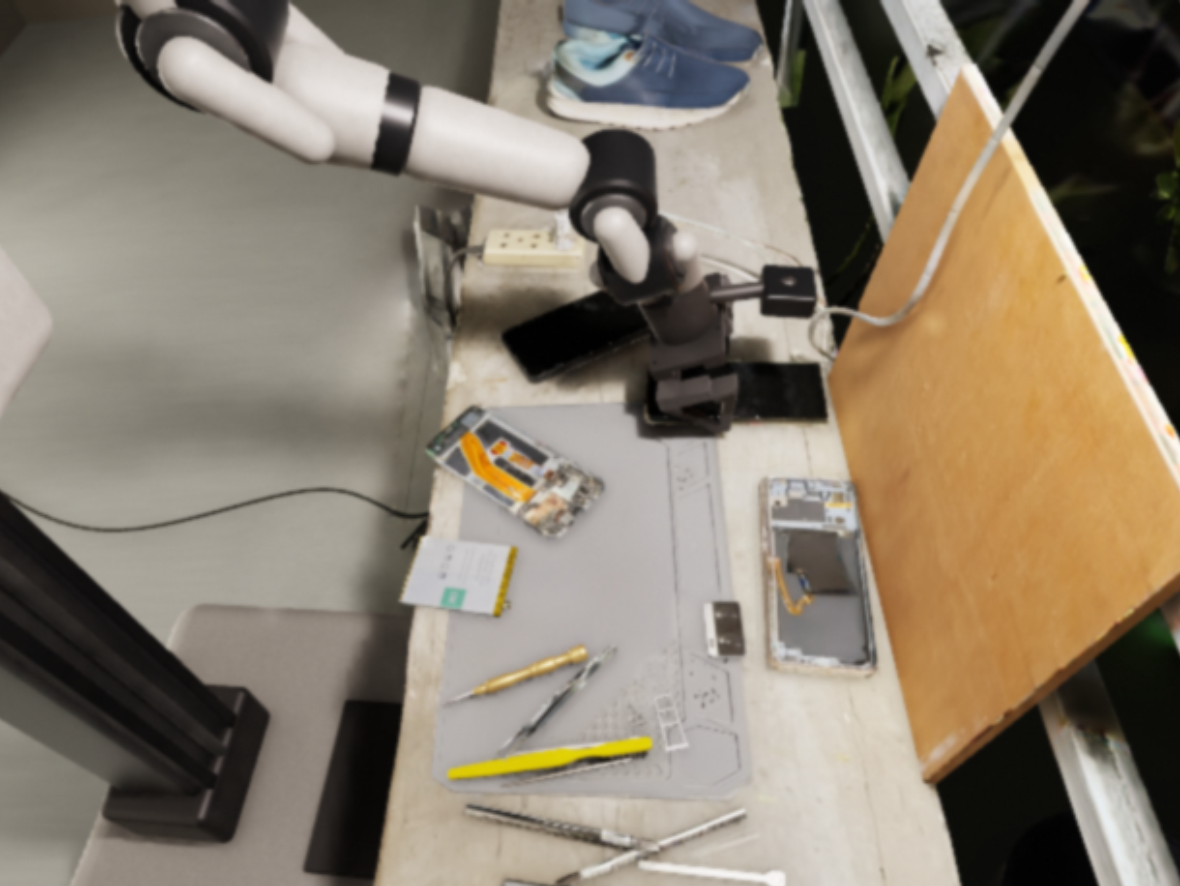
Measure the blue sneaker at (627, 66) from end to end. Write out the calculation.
Physical size ≈ 26.4 cm
Endpoints: (551, 61), (748, 75)
Size in pixels = √((748 − 551)² + (75 − 61)²) = 197 px
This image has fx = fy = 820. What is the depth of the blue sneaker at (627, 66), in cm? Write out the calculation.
Distance from the camera = focal length × physical size / size in pixels = 820 × 26.4 / 197 = 109.9 cm
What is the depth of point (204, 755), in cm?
91.0
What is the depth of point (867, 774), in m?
0.575
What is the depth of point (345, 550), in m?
1.421
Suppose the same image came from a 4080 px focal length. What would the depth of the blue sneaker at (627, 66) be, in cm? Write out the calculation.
Distance from the camera = focal length × physical size / size in pixels = 4080 × 26.4 / 197 = 546.8 cm
